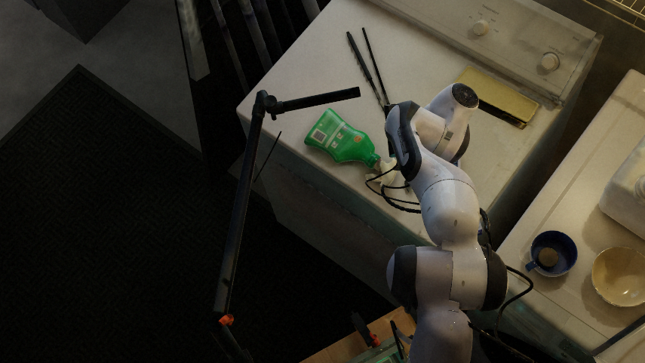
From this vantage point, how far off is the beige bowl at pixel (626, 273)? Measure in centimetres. Approx. 173 centimetres
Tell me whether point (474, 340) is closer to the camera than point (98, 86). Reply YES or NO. YES
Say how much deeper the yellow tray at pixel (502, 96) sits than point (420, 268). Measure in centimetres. Approx. 75 centimetres
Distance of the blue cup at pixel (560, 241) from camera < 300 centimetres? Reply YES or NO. YES
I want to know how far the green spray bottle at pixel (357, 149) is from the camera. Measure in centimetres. Approx. 199 centimetres
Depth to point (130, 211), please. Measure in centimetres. Approx. 307 centimetres
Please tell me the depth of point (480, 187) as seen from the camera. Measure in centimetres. Approx. 195 centimetres
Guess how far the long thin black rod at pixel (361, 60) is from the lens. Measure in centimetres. Approx. 214 centimetres
